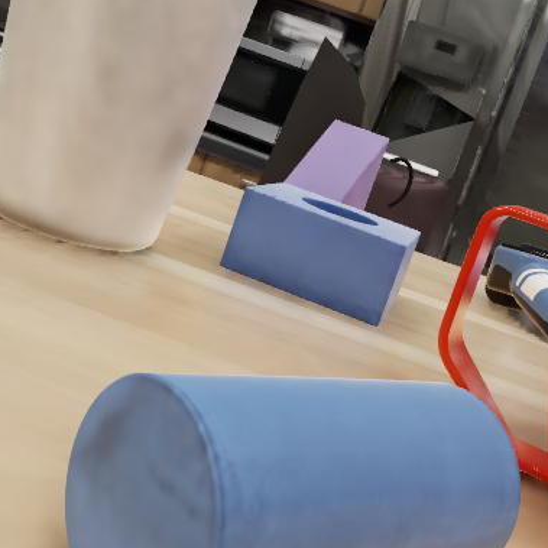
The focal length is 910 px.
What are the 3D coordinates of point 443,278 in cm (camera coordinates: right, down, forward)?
(11.0, 0.3, 58.9)

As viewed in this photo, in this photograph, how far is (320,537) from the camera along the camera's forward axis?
0.447 feet

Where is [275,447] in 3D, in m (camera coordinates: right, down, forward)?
(0.000, 0.025, 0.133)

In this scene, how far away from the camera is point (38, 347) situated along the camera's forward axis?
0.774 feet

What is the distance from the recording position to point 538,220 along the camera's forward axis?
0.821ft

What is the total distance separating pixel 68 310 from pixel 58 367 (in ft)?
0.158

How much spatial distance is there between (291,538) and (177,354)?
0.458 ft

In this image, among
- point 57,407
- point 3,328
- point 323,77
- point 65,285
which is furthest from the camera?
point 323,77

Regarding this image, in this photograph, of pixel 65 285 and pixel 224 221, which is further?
pixel 224 221

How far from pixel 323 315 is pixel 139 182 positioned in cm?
9.3

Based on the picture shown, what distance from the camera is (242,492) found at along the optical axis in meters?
0.126

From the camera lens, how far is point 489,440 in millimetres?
172

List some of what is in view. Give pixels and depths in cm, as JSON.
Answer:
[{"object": "blue block", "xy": [341, 272], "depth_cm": 38.9}, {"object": "cup", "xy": [83, 55], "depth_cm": 32.6}]

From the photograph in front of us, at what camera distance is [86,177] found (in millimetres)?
339

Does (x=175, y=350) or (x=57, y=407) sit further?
(x=175, y=350)

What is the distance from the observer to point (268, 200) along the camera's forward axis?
393 mm

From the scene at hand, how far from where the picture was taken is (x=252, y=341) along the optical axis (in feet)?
1.003

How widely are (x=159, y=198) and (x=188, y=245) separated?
0.205 ft
